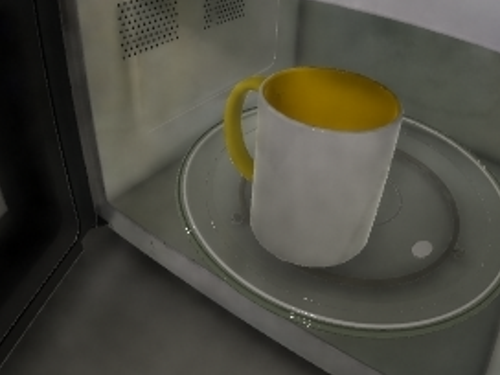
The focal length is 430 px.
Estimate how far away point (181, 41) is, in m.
0.311
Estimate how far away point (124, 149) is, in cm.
31.2
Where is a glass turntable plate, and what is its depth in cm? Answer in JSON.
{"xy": [421, 254], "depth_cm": 24.8}
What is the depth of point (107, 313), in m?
0.278
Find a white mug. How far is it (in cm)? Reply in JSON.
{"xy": [339, 127], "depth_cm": 27.4}
